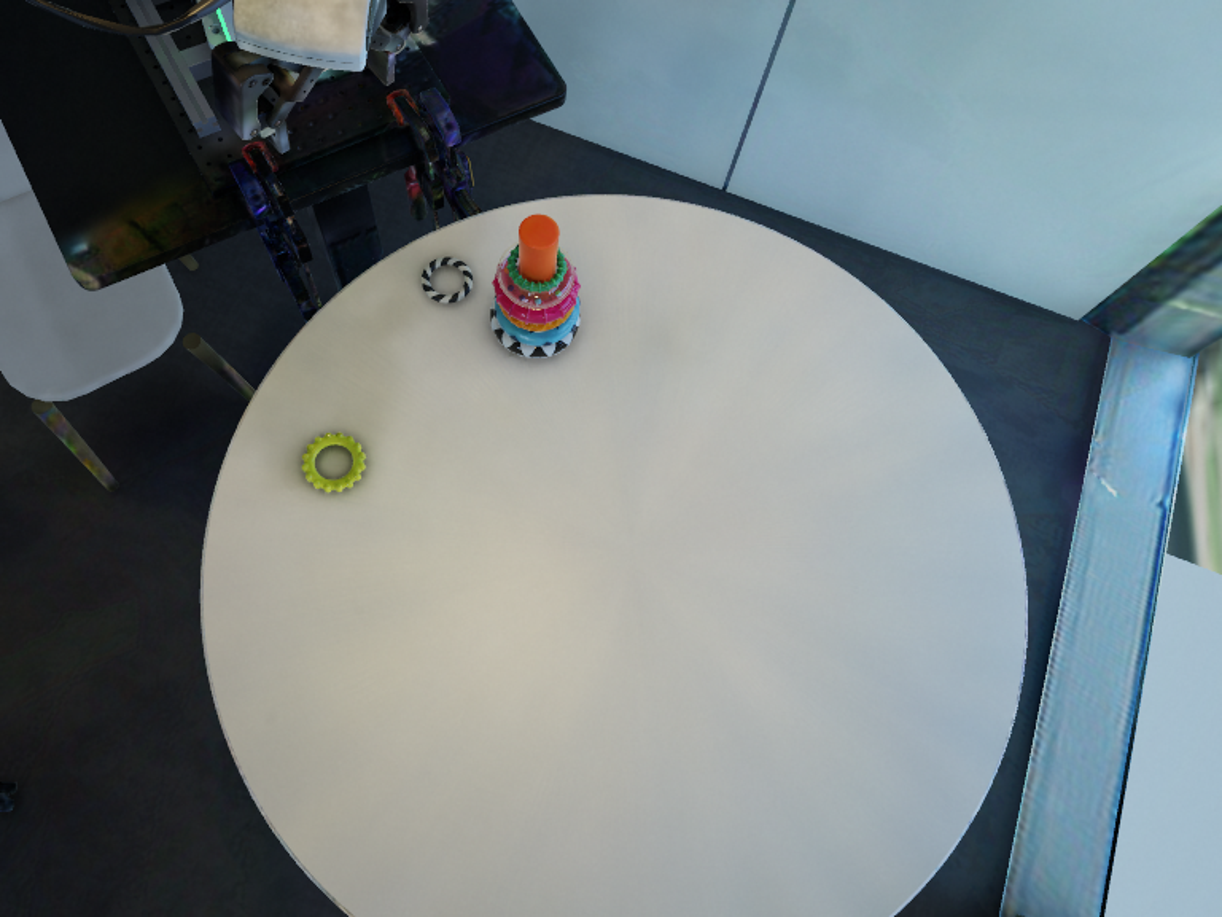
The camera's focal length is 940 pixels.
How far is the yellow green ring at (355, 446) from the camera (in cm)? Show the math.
True span ~ 6.2 cm
Edges: (304, 461), (362, 461)
Span in the image = 362 - 304 = 58 px
Depth = focal length * true span / span in the image = 940 * 6.2 / 58 = 100.5 cm
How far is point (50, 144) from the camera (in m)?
1.09
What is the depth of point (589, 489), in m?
1.06
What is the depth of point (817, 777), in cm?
98.3
